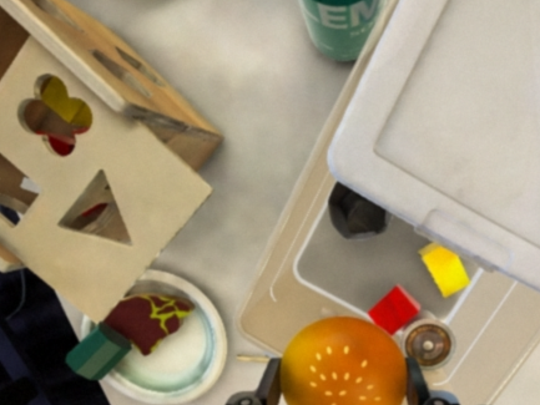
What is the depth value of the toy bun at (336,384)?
6.3 inches
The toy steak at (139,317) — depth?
14.9 inches
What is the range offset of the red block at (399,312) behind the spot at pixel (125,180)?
1.9 inches
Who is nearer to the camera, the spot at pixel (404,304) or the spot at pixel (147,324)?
The spot at pixel (404,304)
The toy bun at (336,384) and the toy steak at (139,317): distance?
10.8 inches
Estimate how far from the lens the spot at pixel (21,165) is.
10.2 inches
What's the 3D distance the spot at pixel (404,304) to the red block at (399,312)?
0.3 inches
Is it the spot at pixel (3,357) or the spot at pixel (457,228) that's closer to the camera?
The spot at pixel (457,228)
